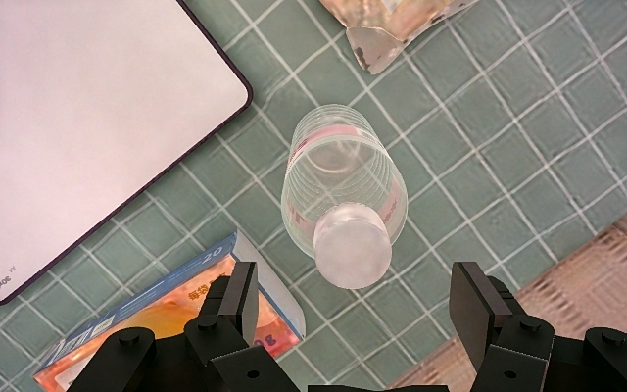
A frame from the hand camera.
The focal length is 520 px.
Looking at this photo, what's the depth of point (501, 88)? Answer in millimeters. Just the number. 405
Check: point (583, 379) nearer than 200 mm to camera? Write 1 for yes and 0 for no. 1
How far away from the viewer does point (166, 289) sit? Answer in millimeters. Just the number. 414
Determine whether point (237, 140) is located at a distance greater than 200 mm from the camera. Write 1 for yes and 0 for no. 1
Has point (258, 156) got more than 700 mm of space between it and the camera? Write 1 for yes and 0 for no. 0
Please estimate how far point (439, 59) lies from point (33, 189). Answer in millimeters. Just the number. 339
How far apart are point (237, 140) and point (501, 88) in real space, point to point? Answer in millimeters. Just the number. 211
